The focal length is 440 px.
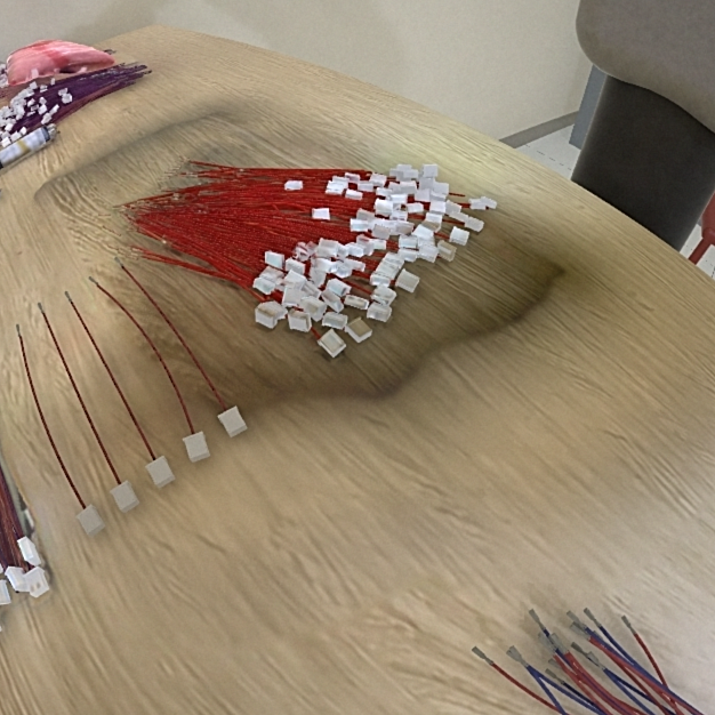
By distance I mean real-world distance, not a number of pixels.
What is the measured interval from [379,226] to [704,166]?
0.263 meters

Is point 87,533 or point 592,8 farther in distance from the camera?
point 592,8

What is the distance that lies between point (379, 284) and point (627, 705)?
0.666ft

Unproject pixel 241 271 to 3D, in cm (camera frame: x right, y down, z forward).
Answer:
(-5.6, -4.1, 20.6)

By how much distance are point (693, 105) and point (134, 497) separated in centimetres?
38.4

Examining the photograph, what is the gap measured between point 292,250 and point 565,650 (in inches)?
8.16

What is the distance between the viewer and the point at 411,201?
246 mm

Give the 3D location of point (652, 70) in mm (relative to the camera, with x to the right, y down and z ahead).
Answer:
(201, -193, 209)

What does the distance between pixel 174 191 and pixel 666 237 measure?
0.379m

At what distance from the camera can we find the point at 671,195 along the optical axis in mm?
271

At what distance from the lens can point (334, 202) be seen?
23.7 cm

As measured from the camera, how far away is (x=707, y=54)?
170mm

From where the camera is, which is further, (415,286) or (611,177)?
(611,177)

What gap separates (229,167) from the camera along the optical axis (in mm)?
264

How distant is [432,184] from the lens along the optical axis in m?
0.254

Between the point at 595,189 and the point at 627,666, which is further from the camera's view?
the point at 595,189

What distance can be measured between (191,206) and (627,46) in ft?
1.017

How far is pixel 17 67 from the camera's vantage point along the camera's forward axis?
37.4cm

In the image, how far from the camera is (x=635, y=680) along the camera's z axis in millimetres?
107

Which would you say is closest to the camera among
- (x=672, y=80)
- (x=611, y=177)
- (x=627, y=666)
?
(x=627, y=666)

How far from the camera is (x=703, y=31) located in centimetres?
16.2

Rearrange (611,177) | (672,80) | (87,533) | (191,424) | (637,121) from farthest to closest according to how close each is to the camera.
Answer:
(611,177), (637,121), (672,80), (191,424), (87,533)

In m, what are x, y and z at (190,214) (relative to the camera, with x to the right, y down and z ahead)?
(-0.094, -0.080, 0.229)
